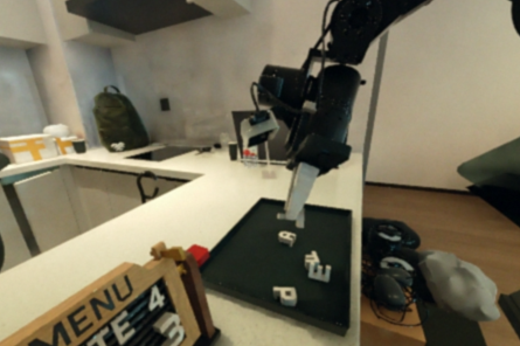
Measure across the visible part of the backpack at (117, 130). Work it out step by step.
Actual span ≈ 36.1 cm
Endpoints: (101, 145), (138, 113)
Span in the image = √((138 - 101)² + (145 - 113)²) = 49 px
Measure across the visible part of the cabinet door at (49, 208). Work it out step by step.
Actual span ≈ 28.0 cm
Endpoints: (27, 218), (69, 201)
Span in the image = √((69 - 27)² + (218 - 201)²) = 45 px
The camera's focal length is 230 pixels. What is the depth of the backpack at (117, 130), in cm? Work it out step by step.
Distance = focal length × actual span / span in the image = 230 × 36.1 / 49 = 169.4 cm
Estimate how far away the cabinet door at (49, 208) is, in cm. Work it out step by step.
Distance = focal length × actual span / span in the image = 230 × 28.0 / 45 = 143.1 cm
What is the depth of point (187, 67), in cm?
153.1
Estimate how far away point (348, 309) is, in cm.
29.3
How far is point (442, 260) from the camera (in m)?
1.262
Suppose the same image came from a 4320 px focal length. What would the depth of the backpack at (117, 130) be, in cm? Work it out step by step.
Distance = focal length × actual span / span in the image = 4320 × 36.1 / 49 = 3182.7 cm
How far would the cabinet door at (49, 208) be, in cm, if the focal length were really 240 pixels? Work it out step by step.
Distance = focal length × actual span / span in the image = 240 × 28.0 / 45 = 149.3 cm
